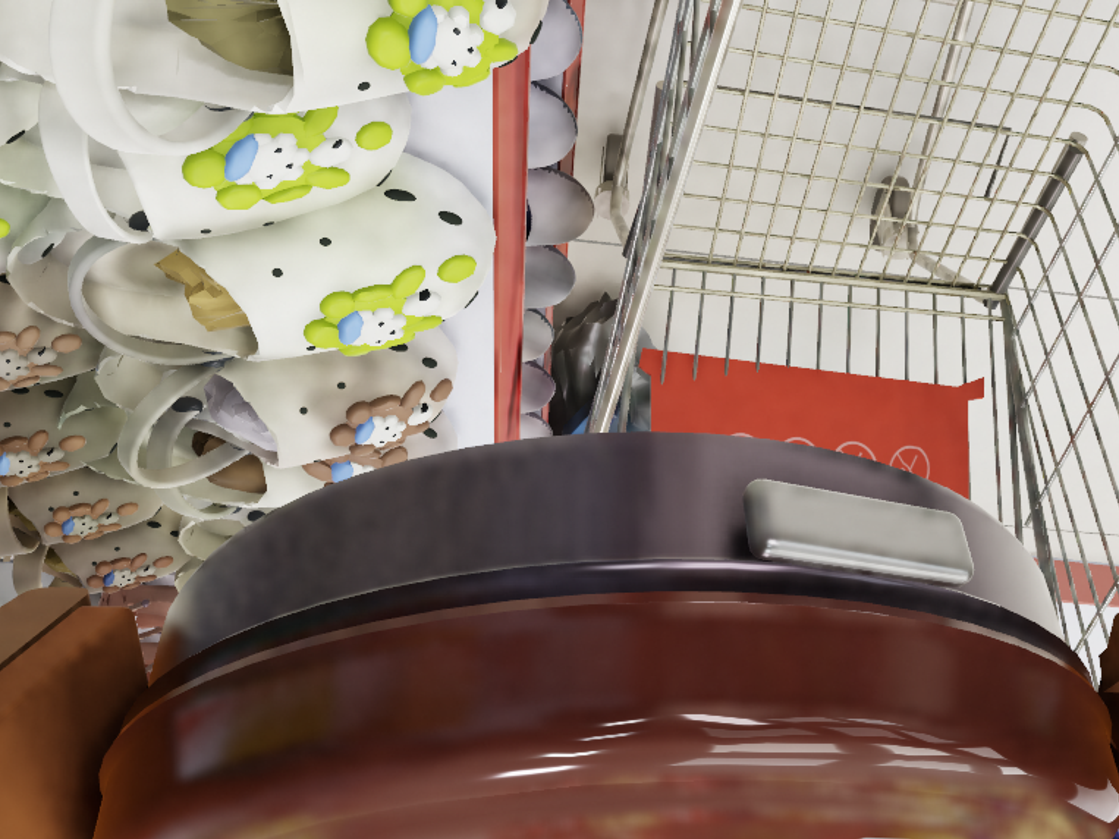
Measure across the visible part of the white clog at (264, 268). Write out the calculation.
Real size ≈ 23.1 cm
Endpoints: (22, 299), (495, 239)
Apparent size = √((495 − 22)² + (299 − 239)²) = 477 px
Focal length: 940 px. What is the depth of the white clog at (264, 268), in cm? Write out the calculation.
Depth = focal length × real size ÷ apparent size = 940 × 23.1 ÷ 477 = 45.5 cm
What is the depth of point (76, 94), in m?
0.28
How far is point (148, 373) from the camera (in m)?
0.53
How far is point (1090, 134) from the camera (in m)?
1.22
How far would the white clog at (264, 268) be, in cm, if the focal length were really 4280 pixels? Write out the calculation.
Depth = focal length × real size ÷ apparent size = 4280 × 23.1 ÷ 477 = 207.3 cm
